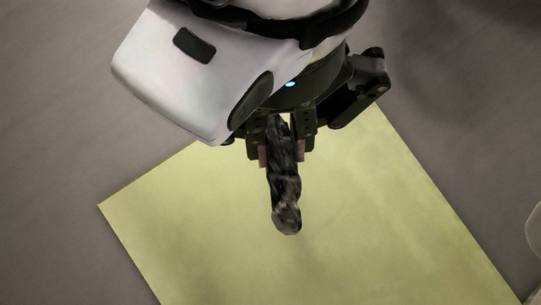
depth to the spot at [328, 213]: 755 millimeters
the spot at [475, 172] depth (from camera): 764 millimeters
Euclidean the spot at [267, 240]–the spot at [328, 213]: 48 millimeters
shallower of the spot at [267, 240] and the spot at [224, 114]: The spot at [224, 114]
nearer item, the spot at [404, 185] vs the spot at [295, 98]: The spot at [295, 98]
